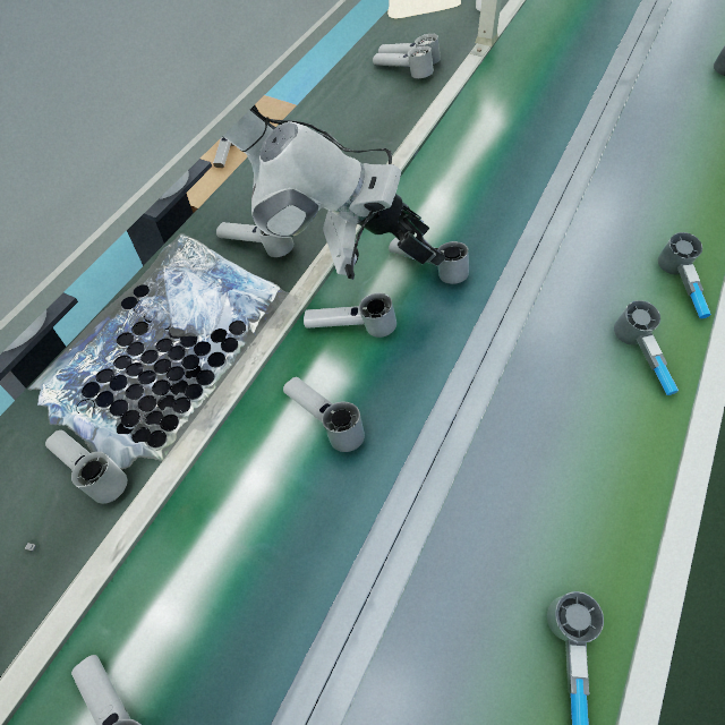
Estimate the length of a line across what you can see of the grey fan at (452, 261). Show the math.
Physical size ≈ 7.6 cm
Edge pixels: (450, 242), (455, 283)
Size in pixels = √((455 - 450)² + (283 - 242)²) = 41 px
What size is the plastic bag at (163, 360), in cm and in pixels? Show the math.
Physical size ≈ 40.8 cm
Edge pixels: (85, 443), (248, 271)
Size in pixels = √((248 - 85)² + (443 - 271)²) = 237 px
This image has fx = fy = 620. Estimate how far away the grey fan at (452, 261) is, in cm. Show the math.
Distance = focal length × physical size / size in pixels = 620 × 7.6 / 41 = 114.9 cm
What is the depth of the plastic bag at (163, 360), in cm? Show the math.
Distance = focal length × physical size / size in pixels = 620 × 40.8 / 237 = 106.7 cm
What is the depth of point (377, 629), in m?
0.799
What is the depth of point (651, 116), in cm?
142.1
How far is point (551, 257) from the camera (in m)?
1.166
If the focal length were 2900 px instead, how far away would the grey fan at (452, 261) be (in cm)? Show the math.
Distance = focal length × physical size / size in pixels = 2900 × 7.6 / 41 = 537.6 cm
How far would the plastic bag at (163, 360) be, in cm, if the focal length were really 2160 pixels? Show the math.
Distance = focal length × physical size / size in pixels = 2160 × 40.8 / 237 = 371.8 cm
